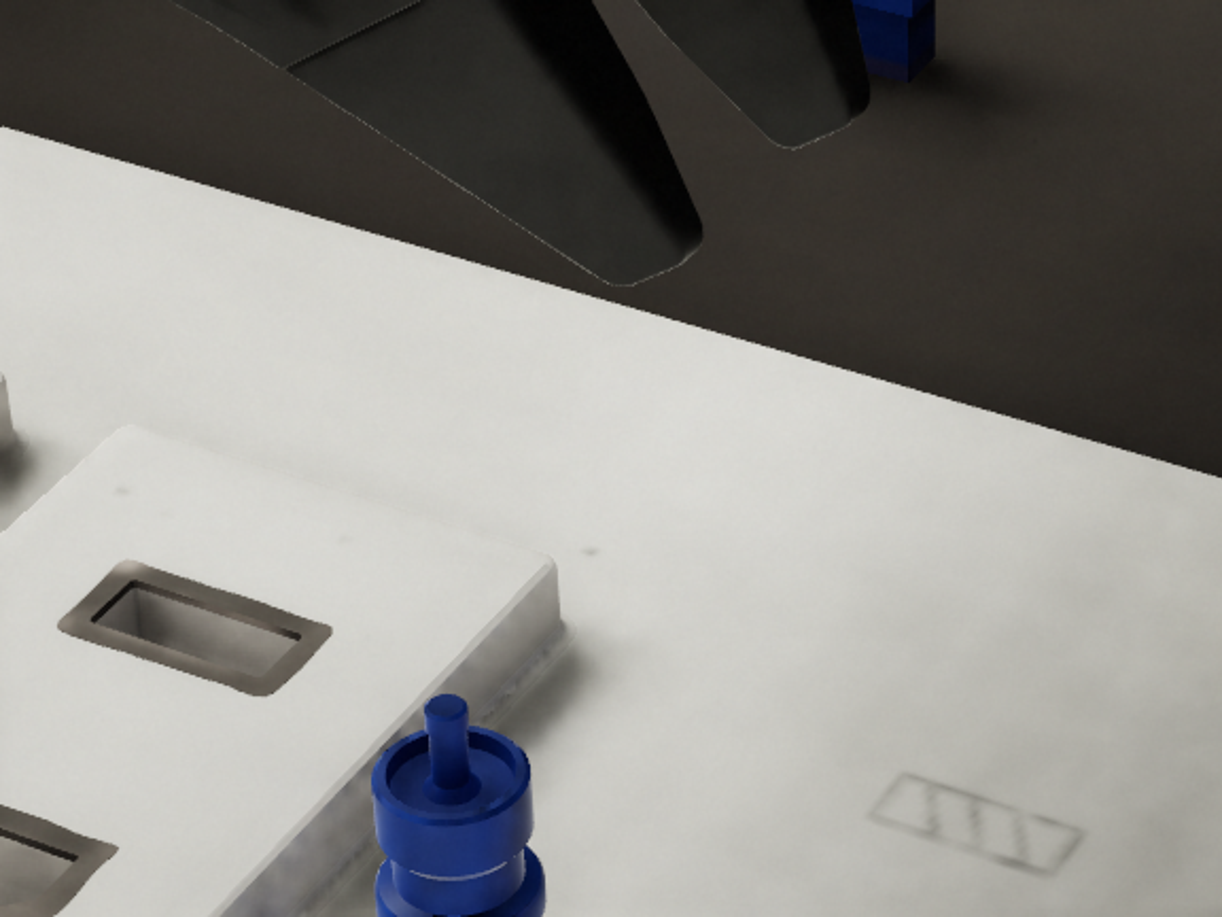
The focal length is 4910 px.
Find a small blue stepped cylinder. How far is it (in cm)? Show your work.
Position in the image: (435, 852)
Edge pixels: (373, 809), (532, 804)
Span in the image = sqrt((532 - 373)^2 + (809 - 804)^2) = 159 px
Real span: about 1.3 cm
Distance = focal length * real span / span in the image = 4910 * 1.3 / 159 = 40.1 cm
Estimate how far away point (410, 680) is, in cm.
45.1
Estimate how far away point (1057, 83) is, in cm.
56.2
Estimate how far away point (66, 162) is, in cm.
54.1
